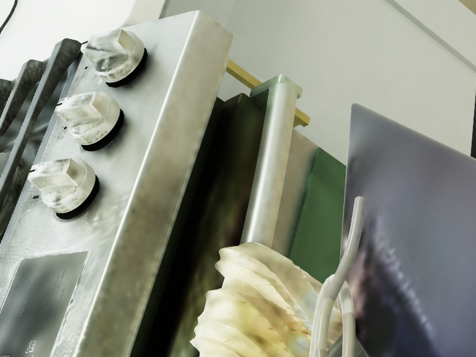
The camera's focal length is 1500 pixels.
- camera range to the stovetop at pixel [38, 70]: 5ft
